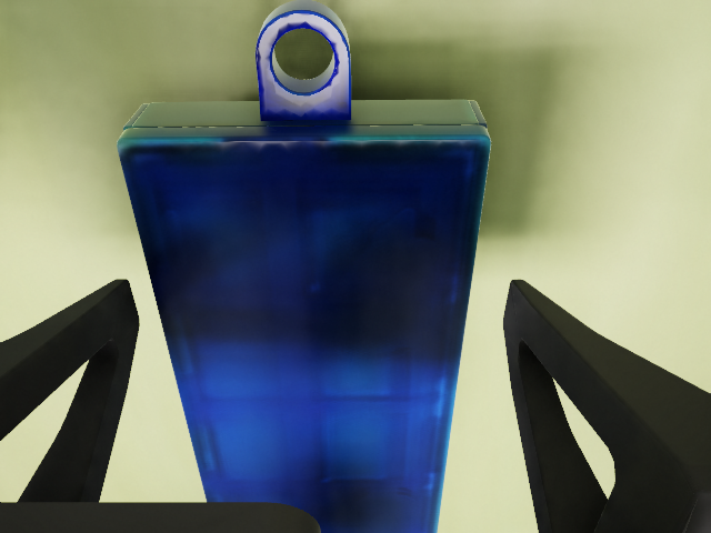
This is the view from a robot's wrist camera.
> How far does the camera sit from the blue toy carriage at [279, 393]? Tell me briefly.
It's 168 mm away.
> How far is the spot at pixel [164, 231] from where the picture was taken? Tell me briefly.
Around 137 mm.
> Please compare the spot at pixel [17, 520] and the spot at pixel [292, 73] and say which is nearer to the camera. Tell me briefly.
Looks like the spot at pixel [17, 520].
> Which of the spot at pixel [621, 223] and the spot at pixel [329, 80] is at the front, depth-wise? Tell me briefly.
That's the spot at pixel [329, 80].
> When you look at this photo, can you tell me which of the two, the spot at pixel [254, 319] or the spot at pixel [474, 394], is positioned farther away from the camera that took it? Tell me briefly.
The spot at pixel [474, 394] is the farther one.
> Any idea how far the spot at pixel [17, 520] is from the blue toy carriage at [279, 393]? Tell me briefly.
I get 99 mm.
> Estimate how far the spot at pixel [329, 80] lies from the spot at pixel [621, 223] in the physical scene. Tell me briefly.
It comes to 107 mm.
